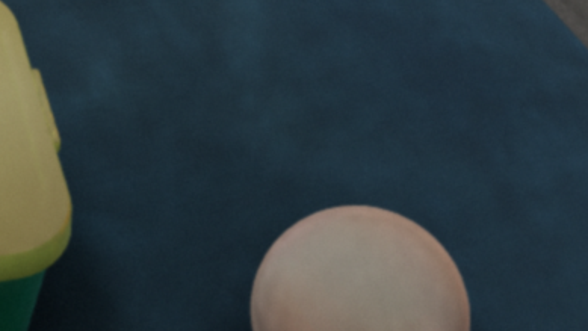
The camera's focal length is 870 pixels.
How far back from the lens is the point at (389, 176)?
33.3 centimeters

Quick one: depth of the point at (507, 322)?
30.5 centimeters

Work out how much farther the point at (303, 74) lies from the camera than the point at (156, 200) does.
6.1 centimeters

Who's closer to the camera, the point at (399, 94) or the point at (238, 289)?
the point at (238, 289)

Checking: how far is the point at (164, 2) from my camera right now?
36.0 centimeters

